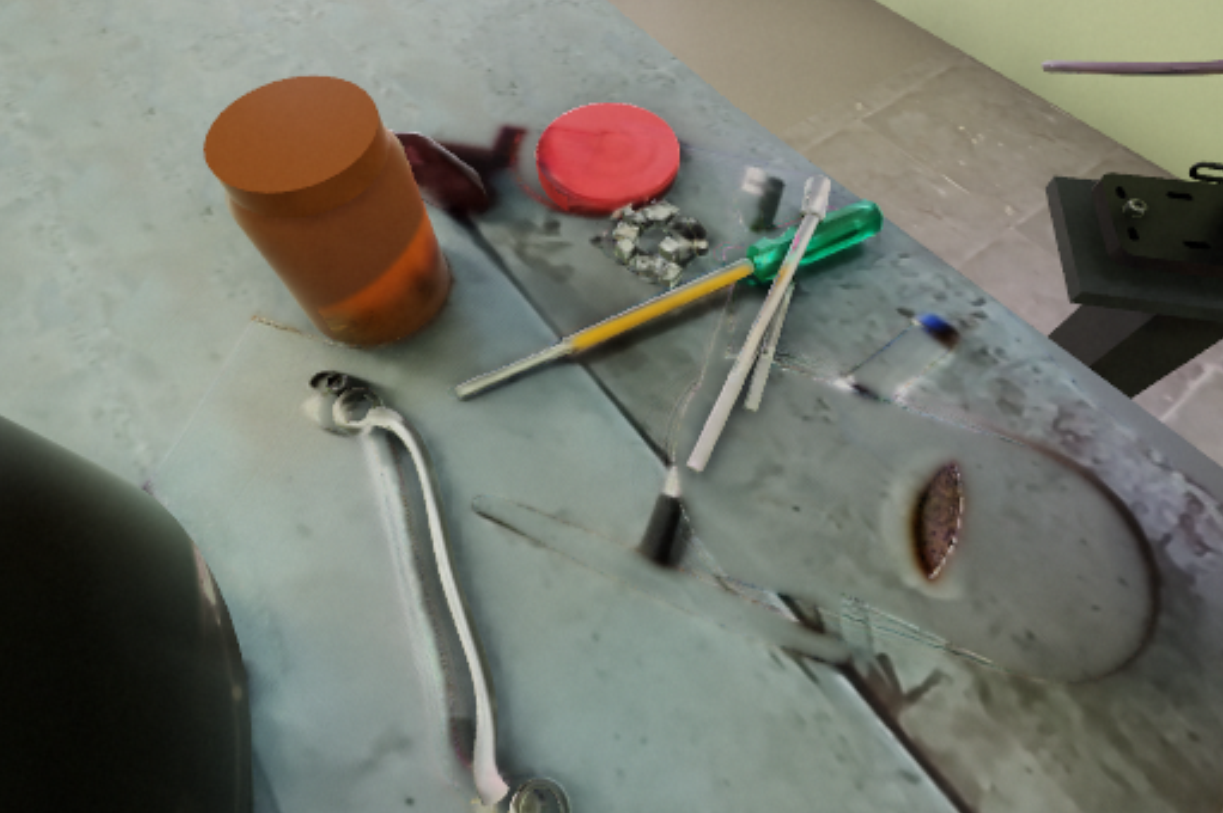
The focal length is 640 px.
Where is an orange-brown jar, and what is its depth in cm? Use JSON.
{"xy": [345, 187], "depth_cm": 30.8}
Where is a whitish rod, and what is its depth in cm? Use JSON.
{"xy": [817, 190], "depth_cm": 40.7}
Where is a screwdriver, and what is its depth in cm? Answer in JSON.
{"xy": [762, 266], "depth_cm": 41.0}
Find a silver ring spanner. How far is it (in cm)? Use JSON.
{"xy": [443, 555], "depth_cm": 31.9}
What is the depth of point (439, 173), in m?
0.457
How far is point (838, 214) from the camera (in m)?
0.421
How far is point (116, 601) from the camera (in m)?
0.217
